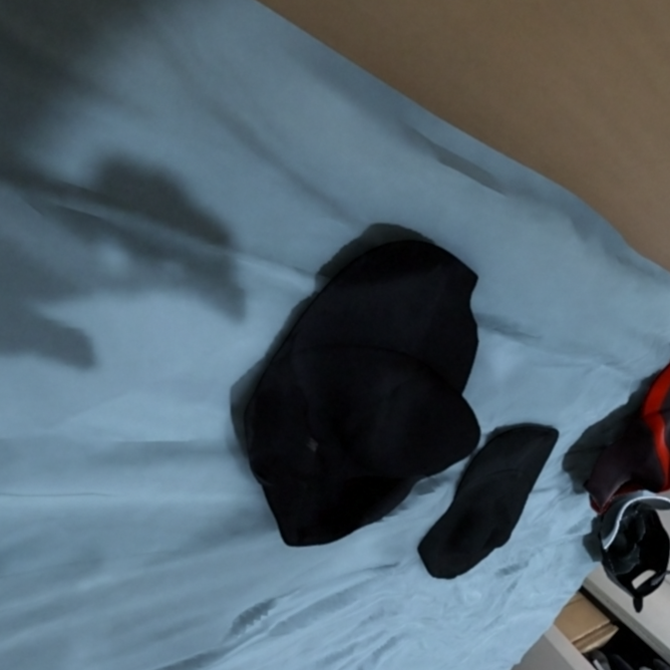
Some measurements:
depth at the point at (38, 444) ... 171 millimetres.
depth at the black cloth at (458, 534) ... 342 millimetres.
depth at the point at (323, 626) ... 328 millimetres.
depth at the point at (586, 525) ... 488 millimetres.
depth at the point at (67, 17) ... 150 millimetres.
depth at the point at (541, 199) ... 216 millimetres.
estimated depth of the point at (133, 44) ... 158 millimetres.
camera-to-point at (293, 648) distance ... 322 millimetres.
